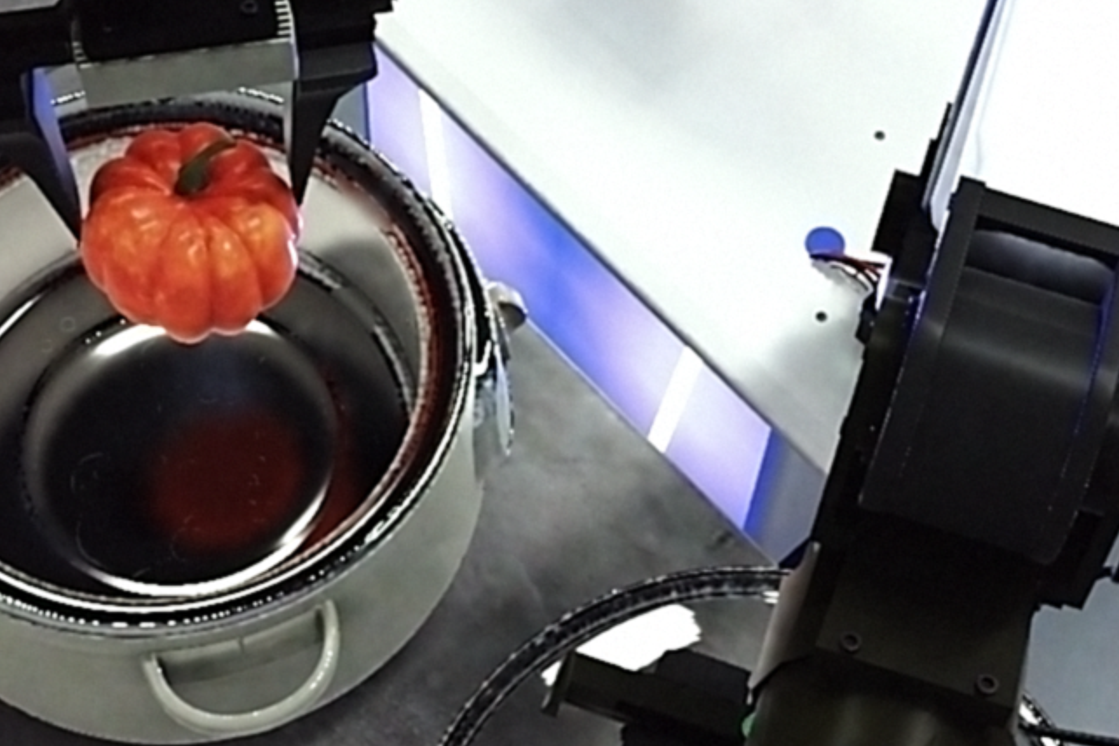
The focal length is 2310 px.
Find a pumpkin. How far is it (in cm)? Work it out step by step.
Position in the image: (189, 206)
Edge pixels: (123, 152), (259, 311)
Apparent size = sqrt((259 - 123)^2 + (311 - 152)^2) = 209 px
Real size ≈ 7.6 cm
Distance = focal length * real size / apparent size = 2310 * 7.6 / 209 = 84.0 cm
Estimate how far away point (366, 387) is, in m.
0.965
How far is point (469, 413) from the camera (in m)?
0.882
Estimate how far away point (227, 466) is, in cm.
94.1
